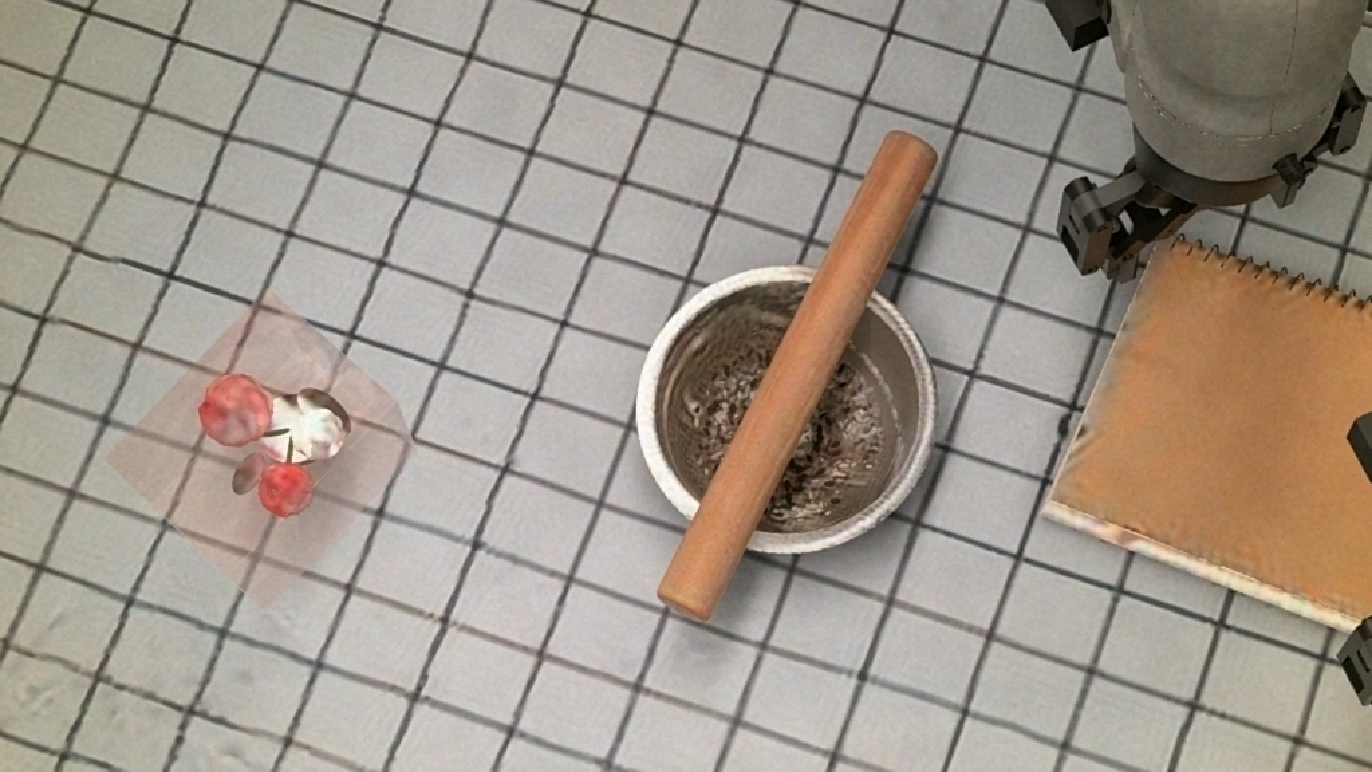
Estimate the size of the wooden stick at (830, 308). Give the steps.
Physical span ≈ 24.9 cm
Edges: (679, 612), (917, 136)
Apparent span = √((917 − 679)² + (612 − 136)²) = 532 px
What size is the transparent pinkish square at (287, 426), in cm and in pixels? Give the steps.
Physical span ≈ 10.9 cm
Edges: (184, 535), (351, 360)
Apparent span = √((351 − 184)² + (535 − 360)²) = 242 px
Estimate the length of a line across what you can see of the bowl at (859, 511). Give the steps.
Physical span ≈ 11.2 cm
Edges: (814, 550), (919, 337)
Apparent span = √((919 − 814)² + (550 − 337)²) = 237 px
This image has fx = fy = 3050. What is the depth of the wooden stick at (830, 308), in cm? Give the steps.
Depth = focal length × physical span / apparent span = 3050 × 24.9 / 532 = 142.8 cm
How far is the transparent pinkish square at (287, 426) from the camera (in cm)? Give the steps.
Depth = focal length × physical span / apparent span = 3050 × 10.9 / 242 = 137.4 cm
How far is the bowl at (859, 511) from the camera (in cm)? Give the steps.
Depth = focal length × physical span / apparent span = 3050 × 11.2 / 237 = 144.1 cm
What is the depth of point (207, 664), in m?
1.439
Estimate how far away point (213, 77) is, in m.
1.531
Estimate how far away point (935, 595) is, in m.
1.424
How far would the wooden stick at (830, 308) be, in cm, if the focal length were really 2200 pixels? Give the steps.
Depth = focal length × physical span / apparent span = 2200 × 24.9 / 532 = 103.0 cm
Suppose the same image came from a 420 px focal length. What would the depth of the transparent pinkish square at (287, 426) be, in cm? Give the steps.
Depth = focal length × physical span / apparent span = 420 × 10.9 / 242 = 18.9 cm
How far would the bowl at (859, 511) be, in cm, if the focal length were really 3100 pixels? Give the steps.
Depth = focal length × physical span / apparent span = 3100 × 11.2 / 237 = 146.5 cm
